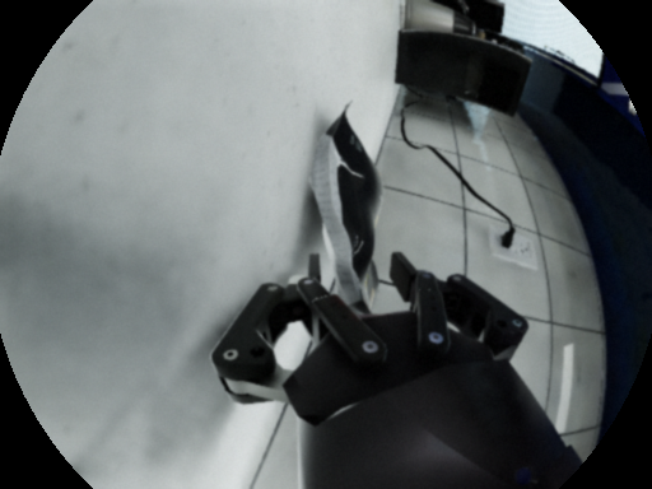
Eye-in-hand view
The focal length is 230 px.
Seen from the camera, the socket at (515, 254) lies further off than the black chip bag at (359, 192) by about 185mm.
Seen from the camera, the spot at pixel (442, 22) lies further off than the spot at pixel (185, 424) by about 273mm.
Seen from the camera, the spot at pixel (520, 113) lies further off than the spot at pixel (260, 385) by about 662mm.
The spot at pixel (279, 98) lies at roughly 87mm from the camera.
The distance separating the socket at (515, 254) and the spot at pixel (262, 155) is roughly 447mm.
